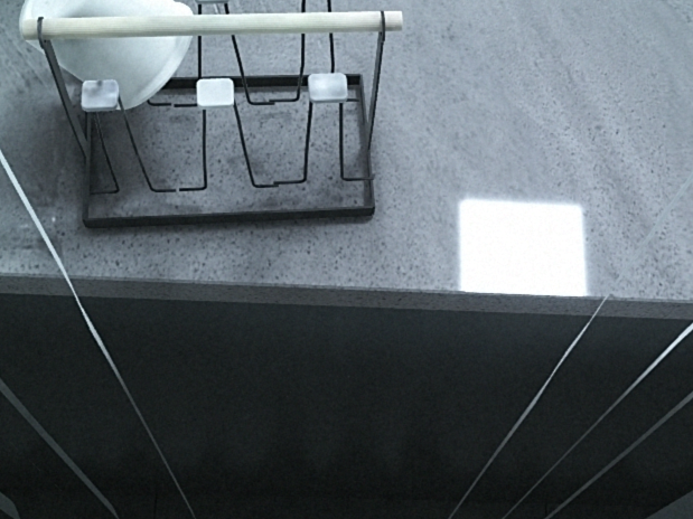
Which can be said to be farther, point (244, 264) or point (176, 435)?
point (176, 435)

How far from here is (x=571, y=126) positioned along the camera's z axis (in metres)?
0.880

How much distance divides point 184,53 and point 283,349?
318mm

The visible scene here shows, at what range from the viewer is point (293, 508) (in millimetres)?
1591

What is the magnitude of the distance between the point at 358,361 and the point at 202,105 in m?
0.377

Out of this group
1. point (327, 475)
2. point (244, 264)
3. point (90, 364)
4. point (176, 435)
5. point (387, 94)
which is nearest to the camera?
point (244, 264)

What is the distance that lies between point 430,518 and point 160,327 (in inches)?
31.67

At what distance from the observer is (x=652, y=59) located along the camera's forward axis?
0.913m

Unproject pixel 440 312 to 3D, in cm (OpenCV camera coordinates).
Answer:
(7.9, 4.5, 86.7)

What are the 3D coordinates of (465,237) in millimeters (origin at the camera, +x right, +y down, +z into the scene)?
(96, -18, 833)

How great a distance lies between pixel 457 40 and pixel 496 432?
0.510 metres

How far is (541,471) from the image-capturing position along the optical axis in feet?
4.595

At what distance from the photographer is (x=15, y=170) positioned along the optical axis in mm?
843

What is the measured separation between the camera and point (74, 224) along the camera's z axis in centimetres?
82.5

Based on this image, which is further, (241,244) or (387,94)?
(387,94)

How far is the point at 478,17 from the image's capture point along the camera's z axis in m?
0.923

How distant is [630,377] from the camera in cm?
101.1
